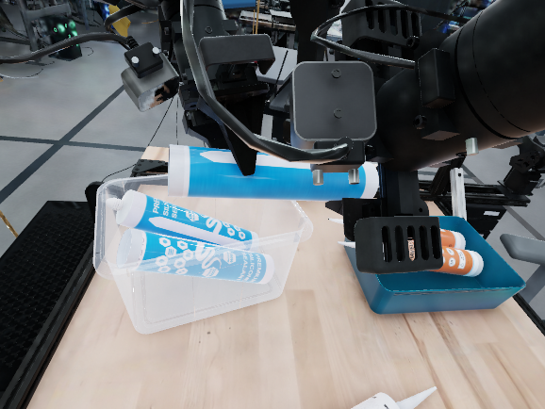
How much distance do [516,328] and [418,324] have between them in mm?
171

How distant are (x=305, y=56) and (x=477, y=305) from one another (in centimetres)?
51.4

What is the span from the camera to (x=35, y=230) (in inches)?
36.00

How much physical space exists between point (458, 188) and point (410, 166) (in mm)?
633

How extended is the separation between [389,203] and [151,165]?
0.64m

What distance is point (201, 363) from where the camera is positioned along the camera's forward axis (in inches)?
15.32

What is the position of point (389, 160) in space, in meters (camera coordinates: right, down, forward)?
(0.069, -0.026, 0.177)

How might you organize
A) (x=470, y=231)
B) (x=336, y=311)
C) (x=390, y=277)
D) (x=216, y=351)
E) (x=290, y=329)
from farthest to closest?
(x=470, y=231) → (x=390, y=277) → (x=336, y=311) → (x=290, y=329) → (x=216, y=351)

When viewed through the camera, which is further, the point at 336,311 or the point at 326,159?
the point at 336,311

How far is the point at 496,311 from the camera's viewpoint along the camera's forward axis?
20.07 inches

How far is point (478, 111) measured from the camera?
0.401 ft

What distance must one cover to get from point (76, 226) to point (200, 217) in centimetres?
69.7

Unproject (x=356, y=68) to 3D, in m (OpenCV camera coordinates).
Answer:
(0.043, -0.069, 0.154)

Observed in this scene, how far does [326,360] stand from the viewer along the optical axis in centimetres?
40.9

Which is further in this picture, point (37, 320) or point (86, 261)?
point (37, 320)

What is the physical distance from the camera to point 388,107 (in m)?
0.16

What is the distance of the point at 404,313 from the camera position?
0.48 m

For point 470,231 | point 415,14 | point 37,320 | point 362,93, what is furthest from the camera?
point 37,320

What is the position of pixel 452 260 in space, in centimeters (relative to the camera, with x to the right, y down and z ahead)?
(31.1, 9.7, 51.6)

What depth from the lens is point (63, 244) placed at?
2.896 ft

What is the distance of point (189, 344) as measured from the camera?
40.7cm

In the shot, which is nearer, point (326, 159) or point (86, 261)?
point (326, 159)

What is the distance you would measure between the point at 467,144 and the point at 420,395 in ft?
1.16
